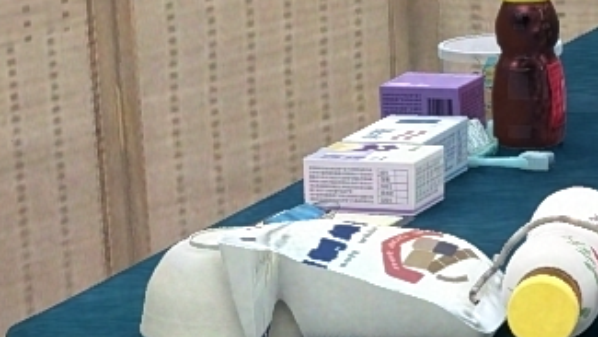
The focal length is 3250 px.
### Less than 4.5m between the lens and the brown bottle at pixel [519, 34]? Write 1 for yes and 0 for no.
1

### Need to know the nearer one: point [227, 302] or point [69, 186].
Point [227, 302].

### depth check: the white bag at pixel [273, 260] vs point [48, 78], which is farther
Point [48, 78].

### checking depth order, point [392, 32] or point [567, 273] nearer the camera?
Point [567, 273].

### Point [184, 210] is how far from the camera in m?
3.37m.

### i need the depth for point [385, 11]
I need it in m.
3.64m.

### What's the spatial distance between the brown bottle at pixel [519, 34] and the white bag at pixel [273, 260] in m?
0.63m.

